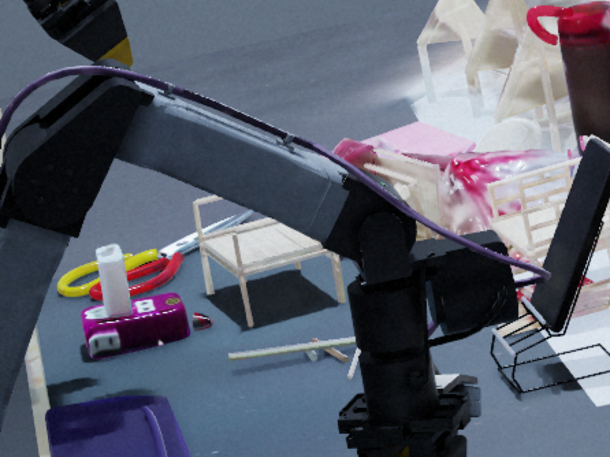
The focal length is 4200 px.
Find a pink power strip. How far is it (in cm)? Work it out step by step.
Pixel: (155, 324)
Endpoints: (117, 245), (141, 350)
Size in pixels = √((141 − 117)² + (350 − 245)²) = 108 px
Physical size ≈ 9.9 cm
Distance from the camera = focal length × physical size / size in pixels = 4200 × 9.9 / 108 = 385.0 cm
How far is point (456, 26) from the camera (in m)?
4.49
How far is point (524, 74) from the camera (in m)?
4.28
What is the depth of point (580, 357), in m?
3.66
